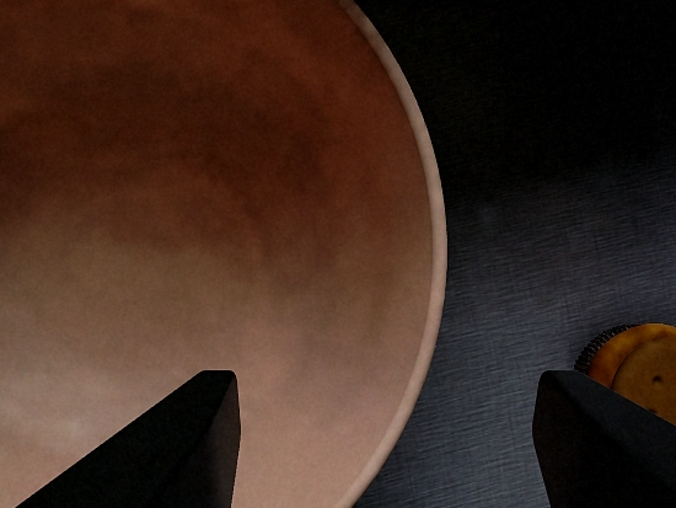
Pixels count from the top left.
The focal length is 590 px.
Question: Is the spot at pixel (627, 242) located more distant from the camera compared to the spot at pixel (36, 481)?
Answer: Yes.

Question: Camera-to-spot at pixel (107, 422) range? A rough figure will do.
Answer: 17cm.

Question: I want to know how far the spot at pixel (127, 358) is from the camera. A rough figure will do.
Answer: 17cm.

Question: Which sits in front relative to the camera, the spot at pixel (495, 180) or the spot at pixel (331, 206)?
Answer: The spot at pixel (331, 206).

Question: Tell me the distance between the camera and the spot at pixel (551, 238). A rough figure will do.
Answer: 19cm.

